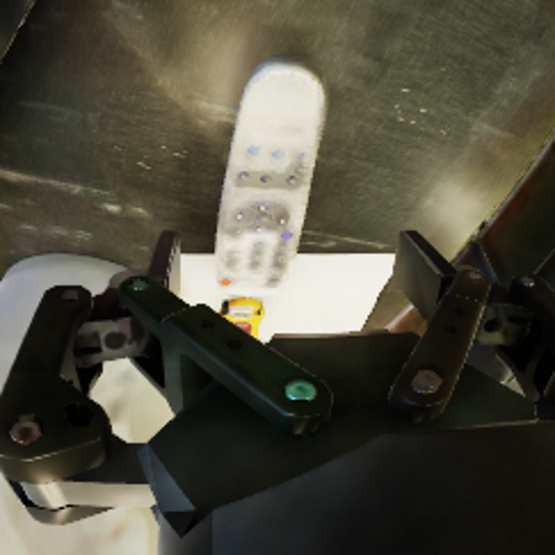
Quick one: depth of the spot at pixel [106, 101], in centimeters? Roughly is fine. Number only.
18
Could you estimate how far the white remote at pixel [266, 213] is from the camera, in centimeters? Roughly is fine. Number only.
22
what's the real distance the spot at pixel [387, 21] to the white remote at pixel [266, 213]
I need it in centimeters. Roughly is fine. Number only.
11
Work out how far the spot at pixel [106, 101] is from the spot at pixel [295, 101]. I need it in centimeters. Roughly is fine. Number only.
9
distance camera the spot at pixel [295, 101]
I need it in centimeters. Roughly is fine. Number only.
17
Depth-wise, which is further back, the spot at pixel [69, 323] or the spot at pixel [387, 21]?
spot at pixel [387, 21]
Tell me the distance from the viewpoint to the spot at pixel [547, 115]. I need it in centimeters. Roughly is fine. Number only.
21
